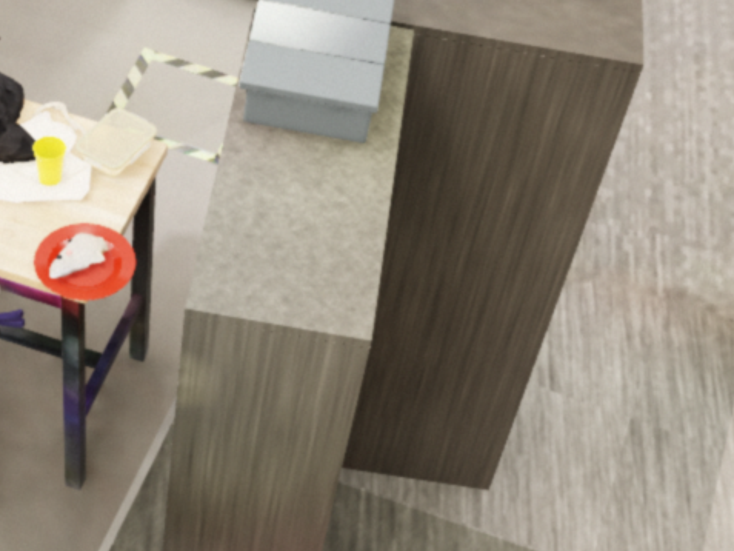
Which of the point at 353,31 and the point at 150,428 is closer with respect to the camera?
the point at 353,31

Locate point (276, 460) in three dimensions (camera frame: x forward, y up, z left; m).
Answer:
(3.660, -0.402, 0.197)

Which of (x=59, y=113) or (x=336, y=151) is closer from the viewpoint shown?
(x=336, y=151)

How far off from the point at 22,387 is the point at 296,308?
7.459ft

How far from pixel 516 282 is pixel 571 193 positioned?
1.264 feet

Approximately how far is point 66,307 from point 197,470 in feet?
3.07

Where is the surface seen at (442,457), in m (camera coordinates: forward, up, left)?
(5.250, -0.569, -0.235)

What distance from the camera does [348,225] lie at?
348.4 centimetres

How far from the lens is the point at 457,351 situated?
4833 millimetres

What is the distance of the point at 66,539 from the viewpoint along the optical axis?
16.566ft

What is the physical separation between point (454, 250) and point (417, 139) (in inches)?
16.63

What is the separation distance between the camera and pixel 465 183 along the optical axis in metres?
4.30

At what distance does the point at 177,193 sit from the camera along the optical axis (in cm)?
597.8

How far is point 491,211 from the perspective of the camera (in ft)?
14.33

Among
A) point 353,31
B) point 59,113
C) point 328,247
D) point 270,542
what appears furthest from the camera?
point 59,113

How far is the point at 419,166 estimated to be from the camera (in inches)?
168.00

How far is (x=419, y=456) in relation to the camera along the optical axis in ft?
17.24
